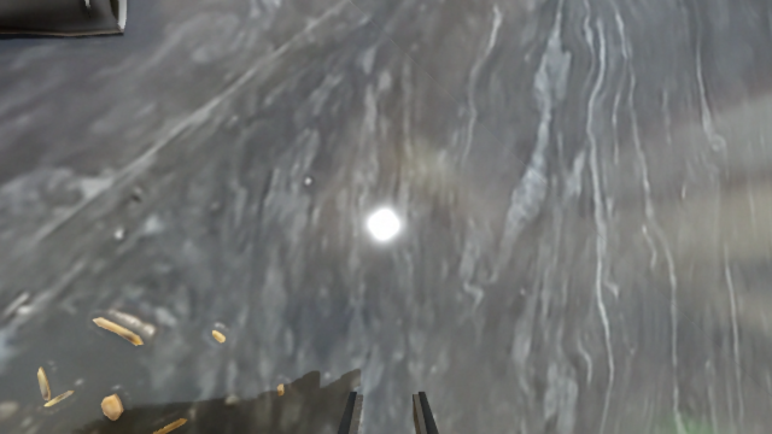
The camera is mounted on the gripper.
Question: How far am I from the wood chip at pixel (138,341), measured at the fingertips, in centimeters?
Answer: 17.2 centimeters

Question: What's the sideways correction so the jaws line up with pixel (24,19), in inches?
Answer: left: 10.0 inches

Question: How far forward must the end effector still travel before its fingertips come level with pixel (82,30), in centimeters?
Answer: 2.8 centimeters

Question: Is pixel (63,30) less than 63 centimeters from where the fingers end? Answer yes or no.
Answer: yes

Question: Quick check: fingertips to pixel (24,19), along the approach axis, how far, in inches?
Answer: 0.5 inches

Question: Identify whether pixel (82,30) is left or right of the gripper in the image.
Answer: left

